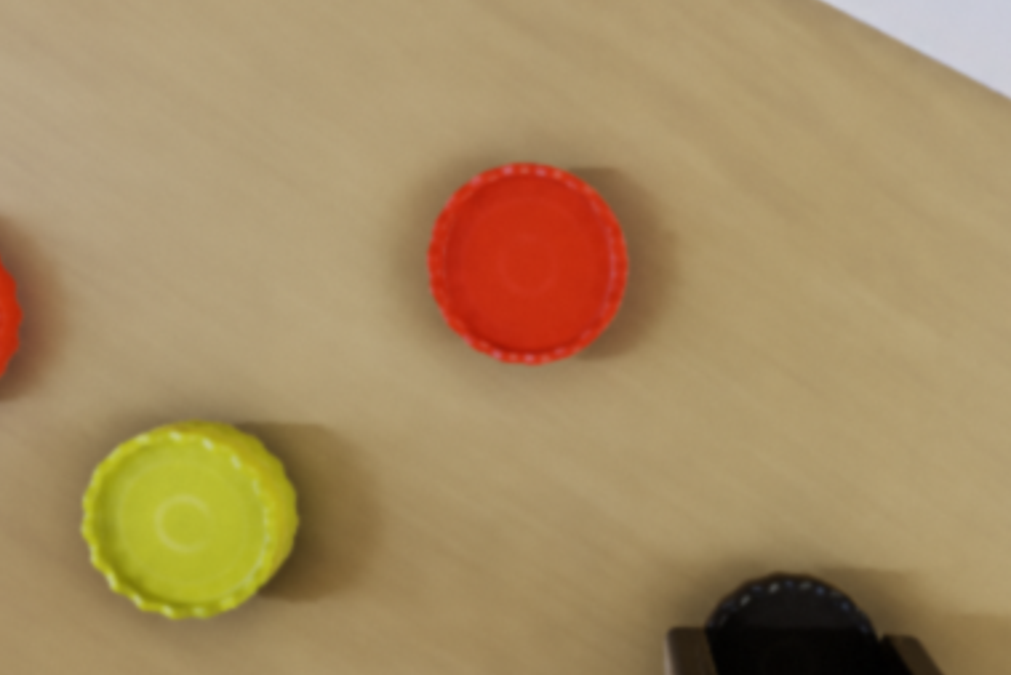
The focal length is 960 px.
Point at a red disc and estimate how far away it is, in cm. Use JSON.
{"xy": [500, 284], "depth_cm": 15.5}
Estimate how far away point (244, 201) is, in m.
0.157
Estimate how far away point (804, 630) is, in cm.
16.3
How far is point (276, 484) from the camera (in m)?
0.160
